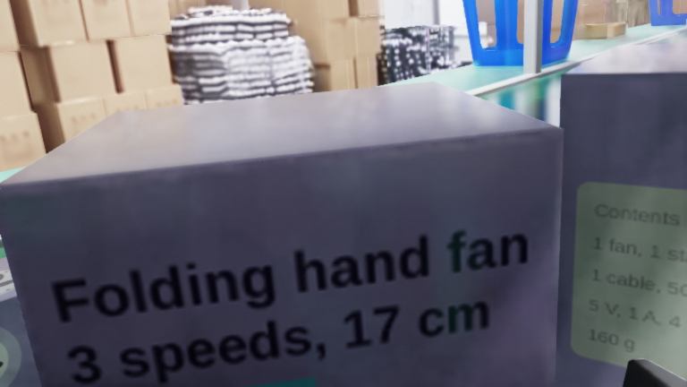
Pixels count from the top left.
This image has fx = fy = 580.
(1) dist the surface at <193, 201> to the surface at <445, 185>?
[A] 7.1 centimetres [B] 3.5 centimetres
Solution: [B] 3.5 centimetres
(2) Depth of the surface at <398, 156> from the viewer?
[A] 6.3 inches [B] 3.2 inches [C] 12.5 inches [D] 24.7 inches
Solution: [B] 3.2 inches
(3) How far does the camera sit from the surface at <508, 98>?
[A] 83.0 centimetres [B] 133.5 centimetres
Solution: [B] 133.5 centimetres
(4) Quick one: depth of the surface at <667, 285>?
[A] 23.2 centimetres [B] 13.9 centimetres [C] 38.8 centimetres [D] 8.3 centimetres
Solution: [B] 13.9 centimetres
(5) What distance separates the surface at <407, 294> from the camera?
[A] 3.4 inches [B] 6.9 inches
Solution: [A] 3.4 inches
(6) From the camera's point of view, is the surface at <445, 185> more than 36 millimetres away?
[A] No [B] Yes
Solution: [B] Yes
